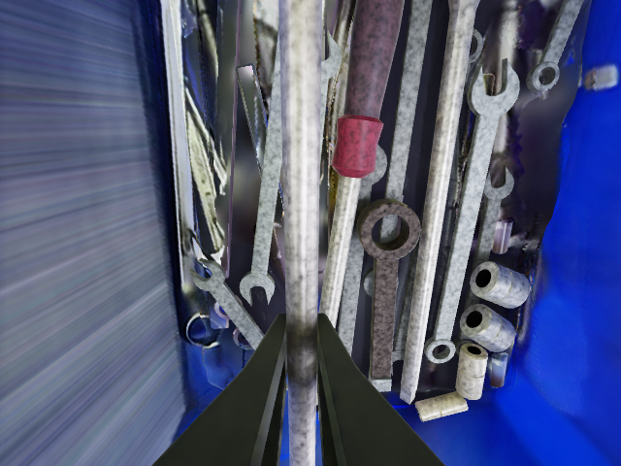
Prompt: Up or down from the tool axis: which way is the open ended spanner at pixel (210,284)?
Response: down

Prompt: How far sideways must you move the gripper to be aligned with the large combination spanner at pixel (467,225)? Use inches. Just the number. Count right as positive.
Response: 4.2

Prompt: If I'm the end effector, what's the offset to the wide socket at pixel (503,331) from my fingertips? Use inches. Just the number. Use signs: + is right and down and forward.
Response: 5.2, 2.7, 2.3

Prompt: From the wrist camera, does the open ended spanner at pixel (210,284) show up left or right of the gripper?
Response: left

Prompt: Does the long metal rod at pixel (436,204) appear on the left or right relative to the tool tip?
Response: right

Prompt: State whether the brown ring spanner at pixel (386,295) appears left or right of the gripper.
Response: right

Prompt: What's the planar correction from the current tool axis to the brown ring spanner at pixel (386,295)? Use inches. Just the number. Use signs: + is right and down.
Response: 2.2, 2.0

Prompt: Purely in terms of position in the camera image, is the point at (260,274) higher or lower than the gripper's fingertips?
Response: higher

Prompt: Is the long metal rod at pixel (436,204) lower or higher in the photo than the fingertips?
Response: higher

